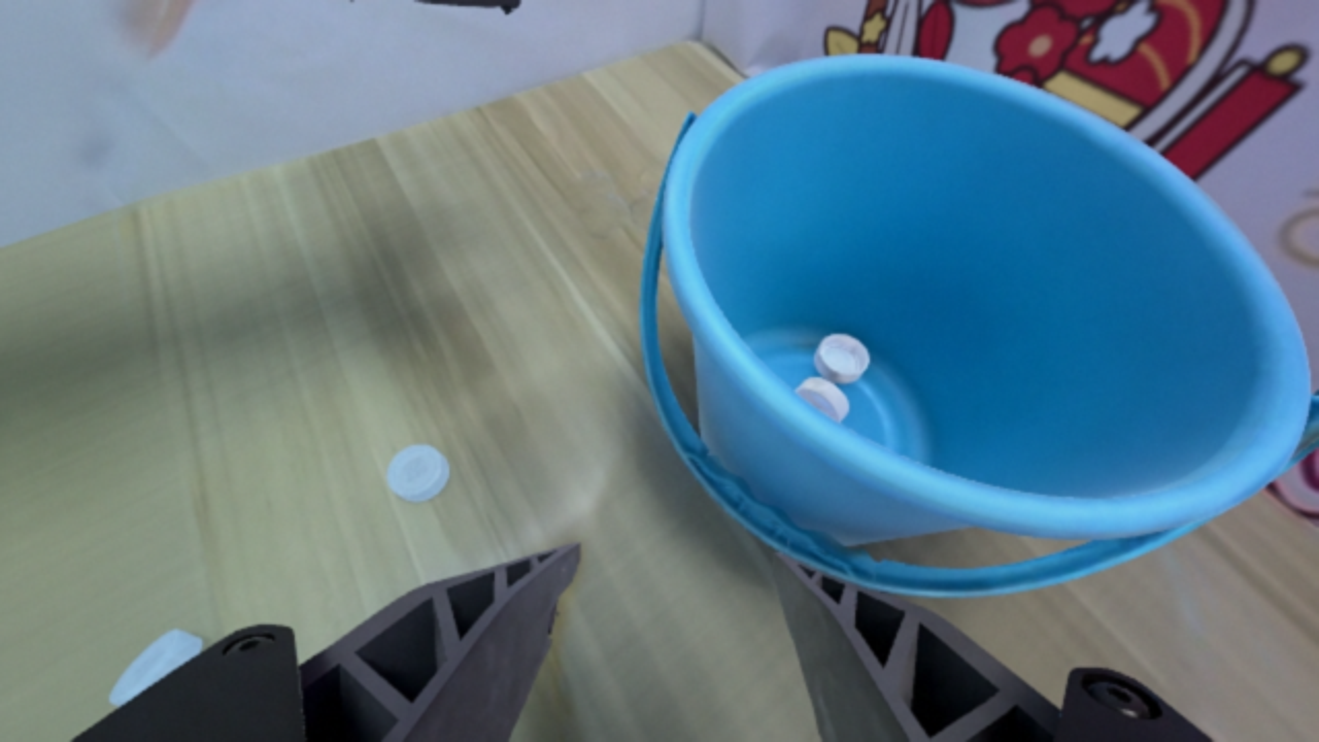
- Exceeds 2 in in width: the bottle cap @ column 415, row 464?
[A] Yes
[B] No
- [B] No
- Please estimate how far the bottle cap @ column 415, row 464 lies from the blue plastic bucket @ column 971, row 223.
[A] 13.4 in
[B] 24.3 in
- [A] 13.4 in
